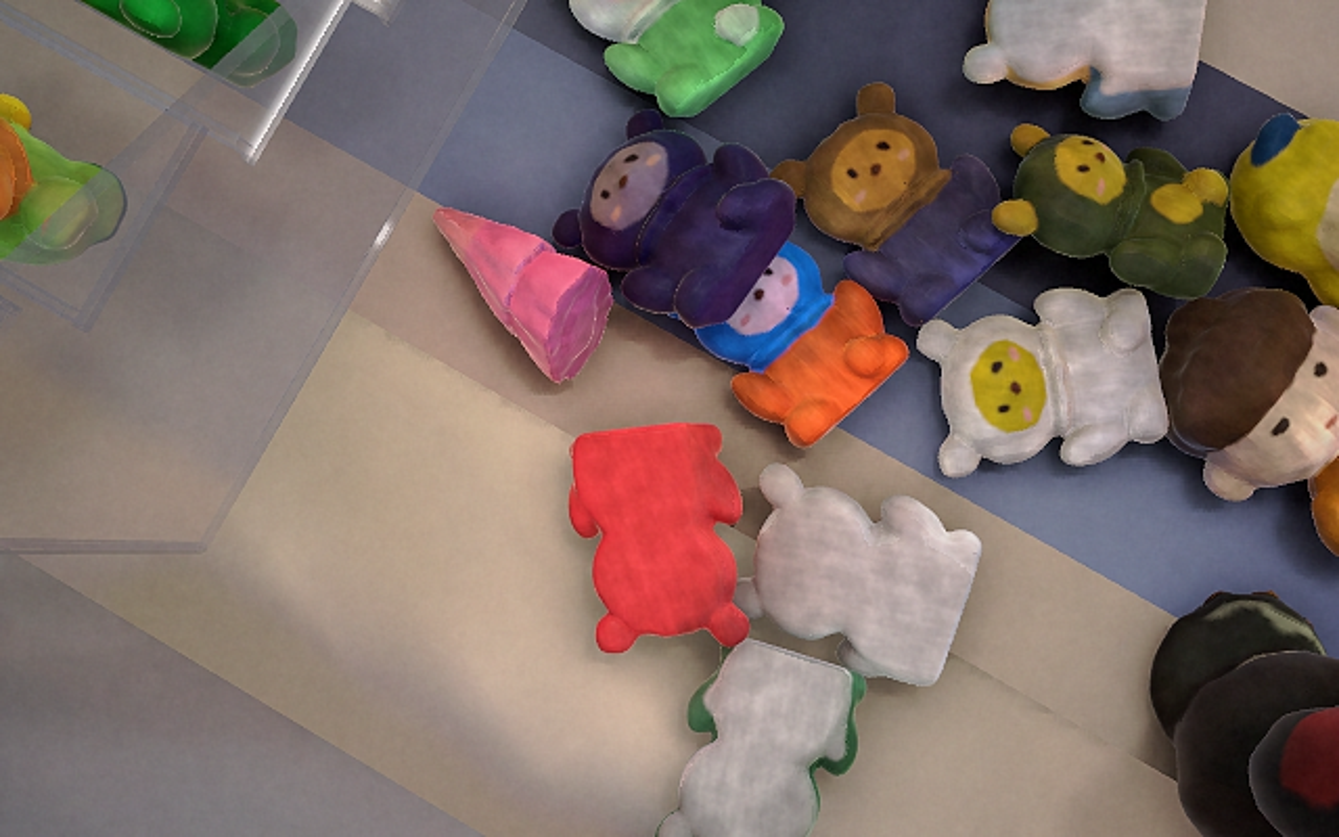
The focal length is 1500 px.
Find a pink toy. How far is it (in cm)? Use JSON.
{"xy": [522, 277], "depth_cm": 34.3}
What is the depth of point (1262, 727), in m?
0.312
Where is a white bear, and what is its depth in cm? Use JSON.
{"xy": [1097, 396], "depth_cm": 34.7}
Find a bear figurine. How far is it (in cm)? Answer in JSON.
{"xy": [852, 187], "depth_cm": 35.2}
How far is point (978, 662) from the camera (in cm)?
35.8
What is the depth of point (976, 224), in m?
0.347
